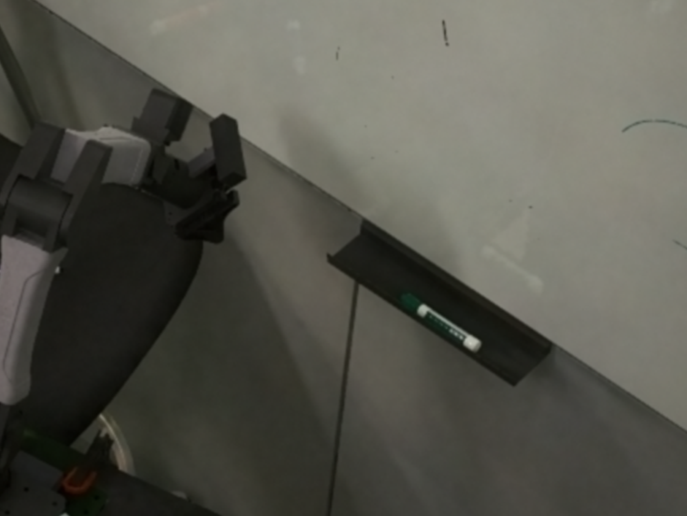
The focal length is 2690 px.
camera proximity pixel (x=537, y=392) vs pixel (x=656, y=48) ... pixel (x=656, y=48)
camera proximity pixel (x=614, y=142) vs pixel (x=272, y=319) ... pixel (x=614, y=142)
the green marker at pixel (x=467, y=340) z distance from camera ... 3.4m
depth at pixel (x=630, y=310) ... 3.3m
pixel (x=381, y=56) observed depth ... 3.3m
